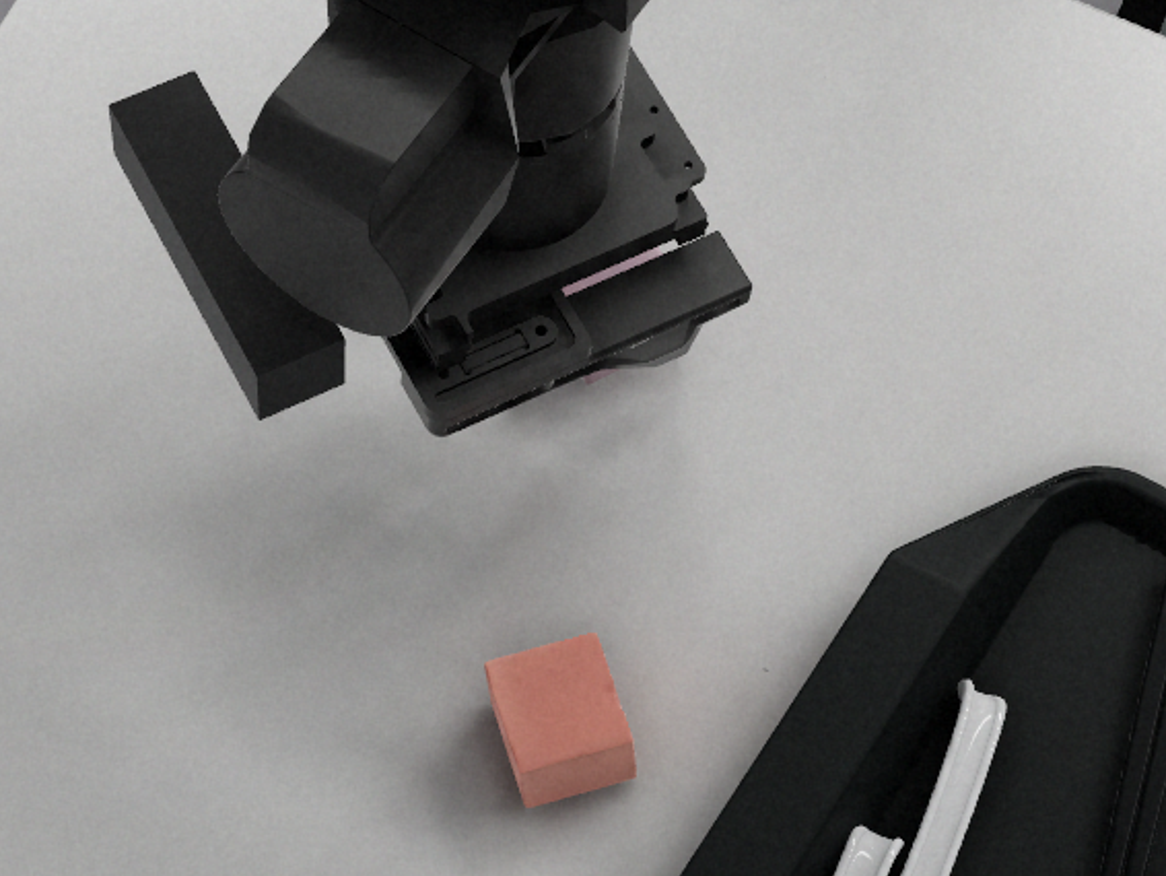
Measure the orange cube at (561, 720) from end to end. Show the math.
Actual span ≈ 4.7 cm
Opposite edges: (539, 647), (584, 793)
Apparent span = √((584 − 539)² + (793 − 647)²) = 153 px
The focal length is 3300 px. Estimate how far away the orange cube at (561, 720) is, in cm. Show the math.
Depth = focal length × actual span ÷ apparent span = 3300 × 4.7 ÷ 153 = 101.4 cm
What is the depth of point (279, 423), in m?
1.015
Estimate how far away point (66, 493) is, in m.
1.006
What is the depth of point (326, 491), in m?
1.006
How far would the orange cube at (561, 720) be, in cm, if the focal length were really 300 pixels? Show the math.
Depth = focal length × actual span ÷ apparent span = 300 × 4.7 ÷ 153 = 9.2 cm
